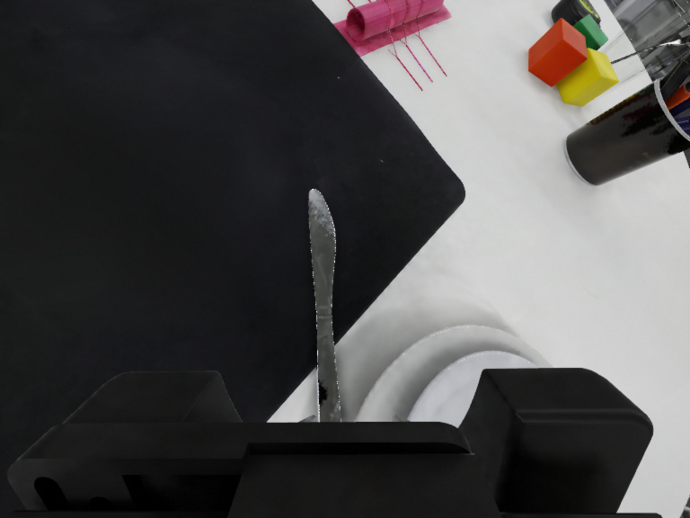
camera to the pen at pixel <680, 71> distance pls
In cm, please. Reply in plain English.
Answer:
Seen from the camera, the pen at pixel <680, 71> lies at a depth of 29.8cm.
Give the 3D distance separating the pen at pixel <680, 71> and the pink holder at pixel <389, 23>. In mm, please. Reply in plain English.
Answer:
The pen at pixel <680, 71> and the pink holder at pixel <389, 23> are 304mm apart.
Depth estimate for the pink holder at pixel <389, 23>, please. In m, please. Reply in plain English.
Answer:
Looking through the camera, the pink holder at pixel <389, 23> is about 0.307m away.
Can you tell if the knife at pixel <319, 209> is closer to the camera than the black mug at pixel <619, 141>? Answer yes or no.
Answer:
Yes
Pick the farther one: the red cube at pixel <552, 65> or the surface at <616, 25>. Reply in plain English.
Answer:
Of the red cube at pixel <552, 65> and the surface at <616, 25>, the one farther from the camera is the surface at <616, 25>.
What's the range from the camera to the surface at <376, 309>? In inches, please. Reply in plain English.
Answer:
In camera coordinates, the surface at <376, 309> has a depth of 9.2in.
